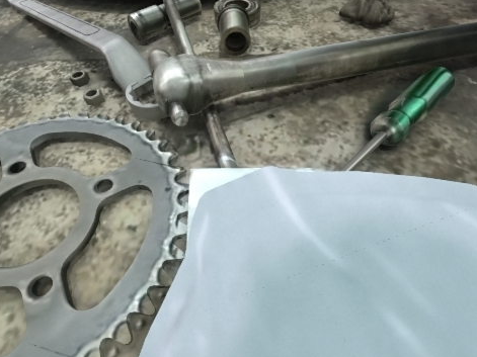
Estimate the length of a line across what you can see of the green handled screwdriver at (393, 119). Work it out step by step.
Actual size ≈ 2.1 cm
Edges: (385, 111), (408, 133)
Apparent size = sqrt((408 - 385)^2 + (133 - 111)^2) = 32 px
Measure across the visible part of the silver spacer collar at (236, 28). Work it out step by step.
Actual size ≈ 3.1 cm
Edges: (217, 30), (249, 28)
Apparent size = sqrt((249 - 217)^2 + (30 - 28)^2) = 32 px
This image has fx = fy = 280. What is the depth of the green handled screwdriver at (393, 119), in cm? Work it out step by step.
Depth = focal length * actual size / apparent size = 280 * 2.1 / 32 = 18.4 cm
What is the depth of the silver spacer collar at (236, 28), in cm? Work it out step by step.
Depth = focal length * actual size / apparent size = 280 * 3.1 / 32 = 27.1 cm
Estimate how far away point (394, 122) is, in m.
0.183
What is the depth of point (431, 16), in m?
0.298
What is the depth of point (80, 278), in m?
0.157
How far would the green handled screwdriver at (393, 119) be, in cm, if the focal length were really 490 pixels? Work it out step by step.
Depth = focal length * actual size / apparent size = 490 * 2.1 / 32 = 32.2 cm
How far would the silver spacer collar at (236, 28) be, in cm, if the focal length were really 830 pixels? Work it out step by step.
Depth = focal length * actual size / apparent size = 830 * 3.1 / 32 = 80.4 cm
